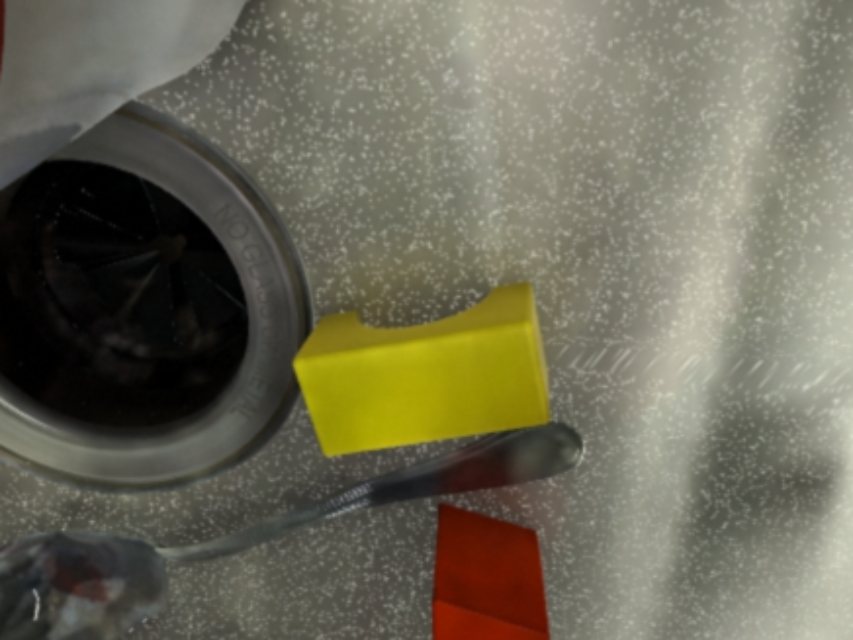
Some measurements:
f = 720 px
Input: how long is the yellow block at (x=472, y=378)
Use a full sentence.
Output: Along its longest axis, the yellow block at (x=472, y=378) measures 6.1 cm.
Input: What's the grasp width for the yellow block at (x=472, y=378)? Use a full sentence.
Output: To grasp the yellow block at (x=472, y=378), the gripper must open about 3.0 cm.
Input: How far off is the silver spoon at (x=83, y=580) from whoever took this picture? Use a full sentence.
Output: The z-distance from the camera to the silver spoon at (x=83, y=580) is 23.7 cm.
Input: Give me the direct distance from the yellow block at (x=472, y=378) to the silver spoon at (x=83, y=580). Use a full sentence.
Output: The estimated distance from the silver spoon at (x=83, y=580) to the yellow block at (x=472, y=378) is 15.9 cm.
